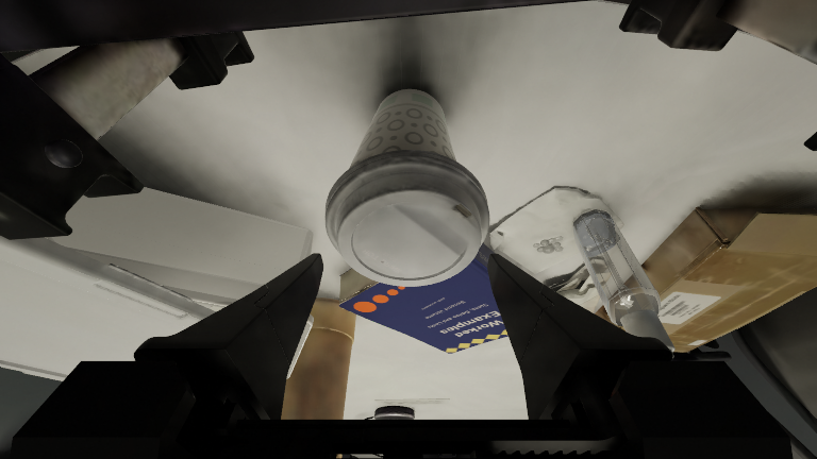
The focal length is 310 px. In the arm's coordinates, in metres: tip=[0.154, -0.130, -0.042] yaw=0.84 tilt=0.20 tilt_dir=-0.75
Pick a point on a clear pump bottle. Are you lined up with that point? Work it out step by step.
Clear pump bottle: pixel (601, 231)
Spot straight below the gripper: (405, 248)
Error right in the picture ≈ 0.189 m
Error up in the picture ≈ -0.094 m, after correcting for the viewing angle (in raw pixels, the point is above the landing spot)
Picture right, in the arm's axes = (cos(yaw), sin(yaw)) = (cos(0.84), sin(0.84)) = (0.667, 0.745)
Picture up, in the arm's axes = (-sin(yaw), cos(yaw)) = (-0.745, 0.667)
Move = error right × picture right + error up × picture up = 0.189 × (0.667, 0.745) + (-0.094) × (-0.745, 0.667) = (0.196, 0.078) m
Target = tip + move = (0.154, -0.130) + (0.196, 0.078) = (0.350, -0.052) m
Distance to move = √(0.196² + 0.078²) = 0.211 m
Lined up (within 0.02 m)? 0.211 ≥ 0.02, so no
